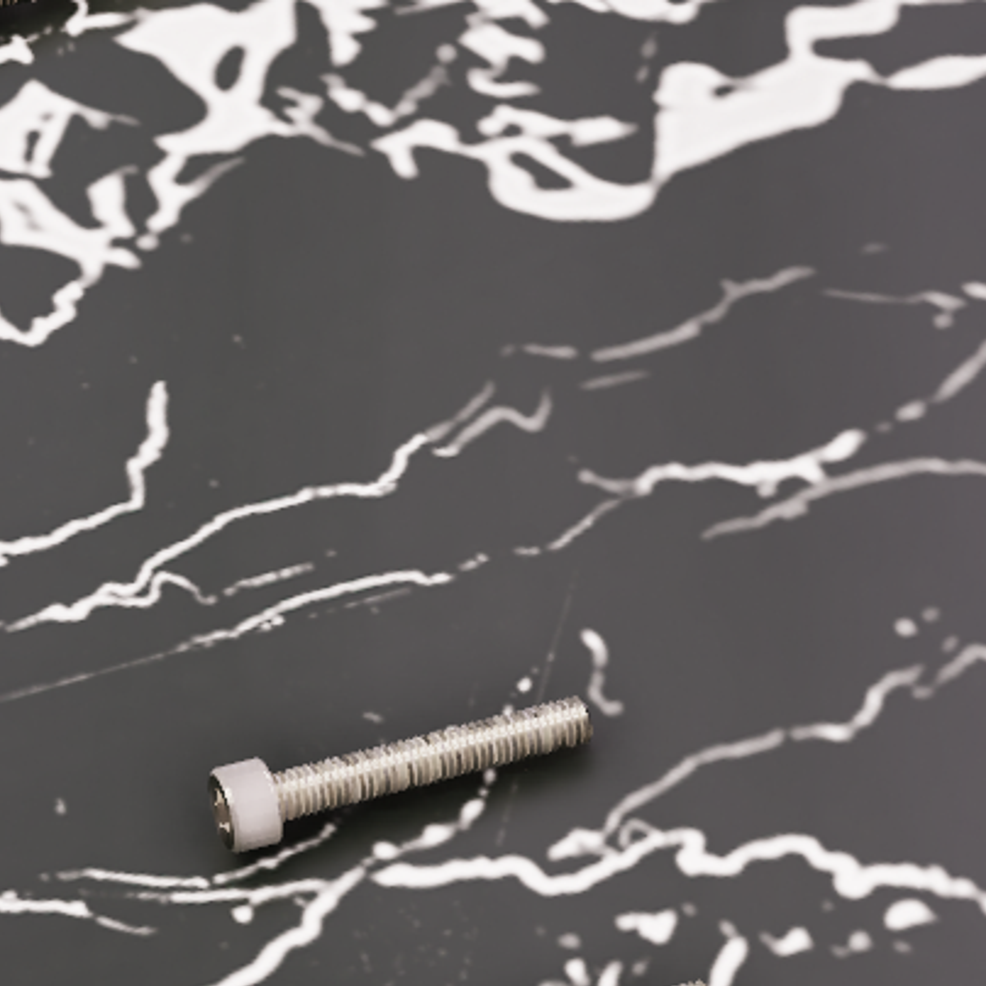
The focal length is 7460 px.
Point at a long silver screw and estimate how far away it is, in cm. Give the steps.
Pixel: (259, 806)
Edge pixels: (212, 814), (590, 719)
Apparent size = √((590 − 212)² + (814 − 719)²) = 390 px
Actual size ≈ 4.6 cm
Distance = focal length × actual size ÷ apparent size = 7460 × 4.6 ÷ 390 = 88.0 cm
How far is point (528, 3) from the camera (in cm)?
98.1
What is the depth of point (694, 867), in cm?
87.6
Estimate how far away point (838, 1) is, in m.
0.978
